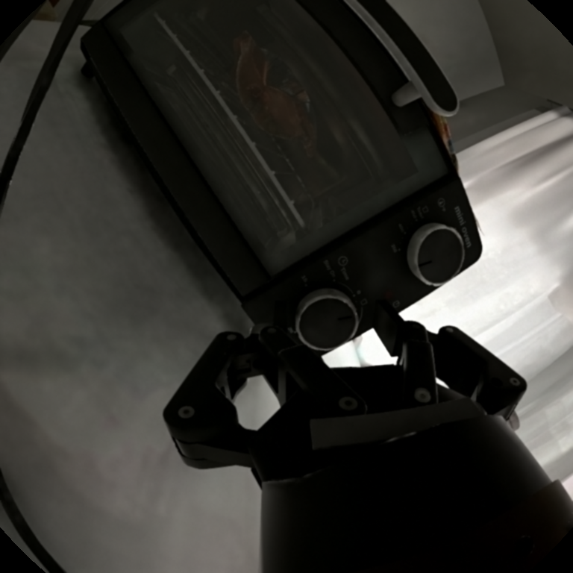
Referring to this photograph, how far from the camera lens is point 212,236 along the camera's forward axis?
0.525 ft

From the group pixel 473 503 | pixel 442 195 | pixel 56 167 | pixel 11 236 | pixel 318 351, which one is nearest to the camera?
pixel 473 503

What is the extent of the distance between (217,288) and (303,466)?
165 millimetres

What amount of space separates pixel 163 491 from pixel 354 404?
9.2cm

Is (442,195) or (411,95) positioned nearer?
(411,95)

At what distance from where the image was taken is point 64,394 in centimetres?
6.6

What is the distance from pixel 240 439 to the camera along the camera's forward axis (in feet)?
0.228

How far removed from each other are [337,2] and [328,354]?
419mm

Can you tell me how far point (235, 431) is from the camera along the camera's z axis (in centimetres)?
7.1

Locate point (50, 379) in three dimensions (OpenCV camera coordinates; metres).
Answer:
(-0.088, 0.035, 0.063)

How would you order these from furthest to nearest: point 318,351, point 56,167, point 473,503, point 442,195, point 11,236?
1. point 318,351
2. point 442,195
3. point 56,167
4. point 11,236
5. point 473,503

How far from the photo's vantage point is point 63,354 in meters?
0.073

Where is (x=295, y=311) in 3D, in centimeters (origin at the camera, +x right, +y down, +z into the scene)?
(0.6, 1.7, 17.9)

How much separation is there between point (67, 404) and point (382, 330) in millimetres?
165

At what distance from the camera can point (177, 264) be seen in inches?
6.63

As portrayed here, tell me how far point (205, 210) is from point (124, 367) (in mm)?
105

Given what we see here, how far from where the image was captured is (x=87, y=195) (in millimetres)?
113

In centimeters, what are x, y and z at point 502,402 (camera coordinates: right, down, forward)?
(8.5, 4.5, 6.9)

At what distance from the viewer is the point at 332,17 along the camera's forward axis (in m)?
0.106

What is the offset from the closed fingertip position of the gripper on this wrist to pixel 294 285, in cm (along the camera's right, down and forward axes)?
(-2.4, -1.6, 0.3)

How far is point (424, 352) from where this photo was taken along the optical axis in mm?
90

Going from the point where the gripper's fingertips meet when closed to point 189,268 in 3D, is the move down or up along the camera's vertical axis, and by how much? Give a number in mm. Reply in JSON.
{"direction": "up", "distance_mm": 29}

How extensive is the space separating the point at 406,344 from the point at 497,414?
0.052m

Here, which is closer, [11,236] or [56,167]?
[11,236]

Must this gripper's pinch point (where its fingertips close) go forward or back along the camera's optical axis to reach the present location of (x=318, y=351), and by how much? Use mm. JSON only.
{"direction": "forward", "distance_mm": 21}

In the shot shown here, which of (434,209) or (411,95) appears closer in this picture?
(411,95)

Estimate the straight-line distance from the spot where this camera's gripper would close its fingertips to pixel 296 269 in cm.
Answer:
3.5
